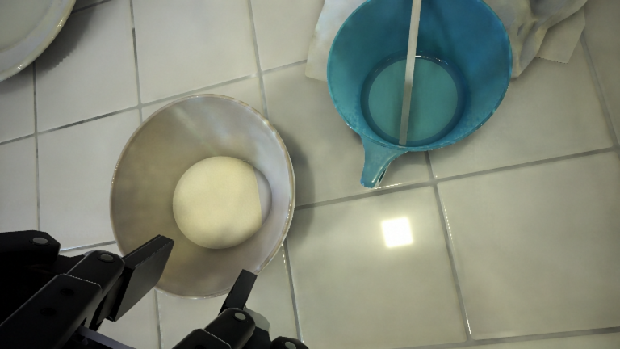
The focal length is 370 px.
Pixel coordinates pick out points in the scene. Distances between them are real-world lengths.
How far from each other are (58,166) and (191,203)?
15.3cm

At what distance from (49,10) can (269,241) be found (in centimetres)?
29.8

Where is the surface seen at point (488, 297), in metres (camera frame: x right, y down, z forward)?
(0.114, 0.078, 0.237)

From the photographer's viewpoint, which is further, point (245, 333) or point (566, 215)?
point (566, 215)

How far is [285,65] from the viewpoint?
29.3 centimetres

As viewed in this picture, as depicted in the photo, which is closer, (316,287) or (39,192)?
(316,287)

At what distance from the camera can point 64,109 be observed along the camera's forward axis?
0.34 metres

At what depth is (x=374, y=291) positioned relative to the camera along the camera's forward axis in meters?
0.25

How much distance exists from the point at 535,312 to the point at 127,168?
0.28 m

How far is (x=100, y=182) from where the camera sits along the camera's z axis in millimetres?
320

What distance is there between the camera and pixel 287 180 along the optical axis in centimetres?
24.1

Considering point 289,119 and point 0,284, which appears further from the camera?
point 289,119

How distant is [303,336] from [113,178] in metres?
0.17

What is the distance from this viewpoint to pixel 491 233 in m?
0.24

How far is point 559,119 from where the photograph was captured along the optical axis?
0.24 metres

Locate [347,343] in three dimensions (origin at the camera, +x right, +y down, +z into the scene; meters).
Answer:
(0.026, 0.115, 0.253)

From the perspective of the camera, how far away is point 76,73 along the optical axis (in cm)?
34.3

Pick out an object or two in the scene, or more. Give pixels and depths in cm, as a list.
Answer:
- thin stick (411, 70): 22.9 cm
- bowl (142, 189): 26.0 cm
